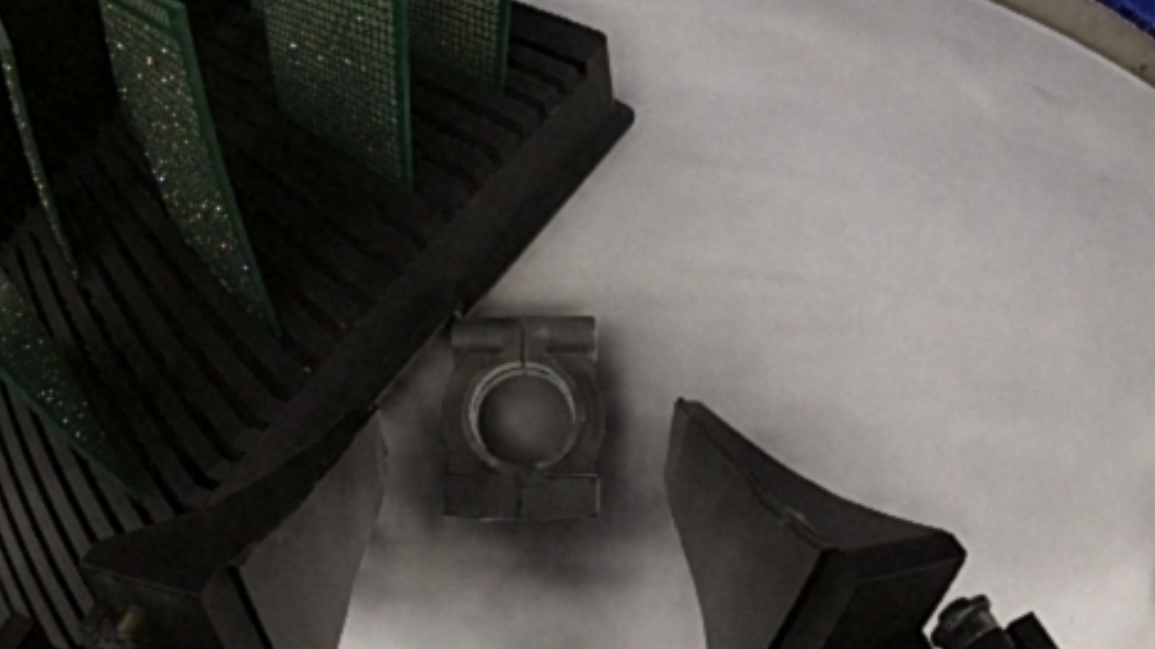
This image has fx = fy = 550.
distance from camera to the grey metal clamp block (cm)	13.6
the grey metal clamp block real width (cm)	4.0
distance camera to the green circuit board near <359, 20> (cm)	10.8
